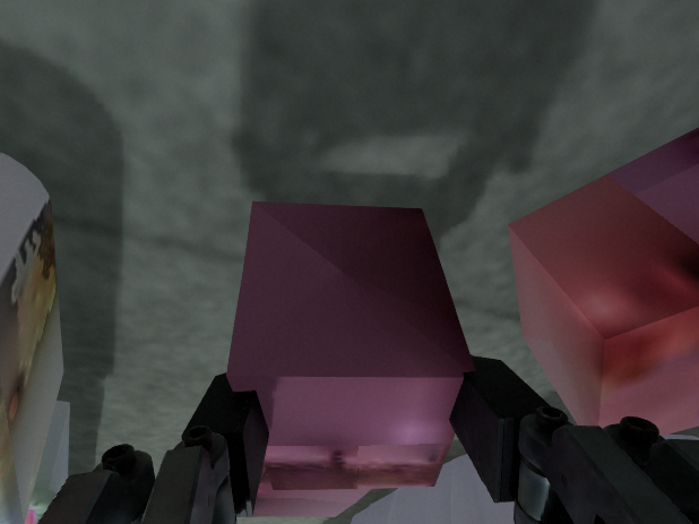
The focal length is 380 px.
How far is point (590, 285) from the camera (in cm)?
12.9
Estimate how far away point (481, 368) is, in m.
0.10
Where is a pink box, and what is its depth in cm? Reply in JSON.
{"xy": [338, 325], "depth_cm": 10.1}
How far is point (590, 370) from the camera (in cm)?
14.0
